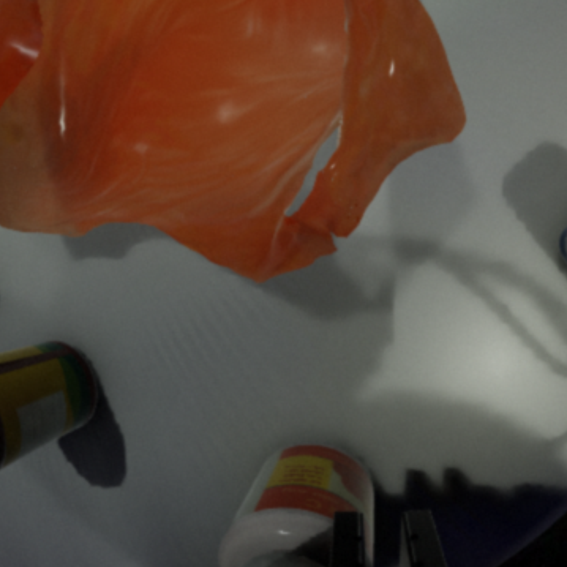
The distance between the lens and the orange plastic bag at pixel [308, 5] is 7.6 in.
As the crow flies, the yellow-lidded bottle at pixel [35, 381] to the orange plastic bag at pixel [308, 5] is 8.8 in.
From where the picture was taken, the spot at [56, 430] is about 7.6 in away.
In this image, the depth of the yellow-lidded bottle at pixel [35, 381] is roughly 7.2 in.
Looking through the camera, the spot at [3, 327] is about 9.5 in away.
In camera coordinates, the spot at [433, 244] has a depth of 7.5 in.
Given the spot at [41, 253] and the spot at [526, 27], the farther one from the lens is the spot at [41, 253].
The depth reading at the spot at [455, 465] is 7.6 in.
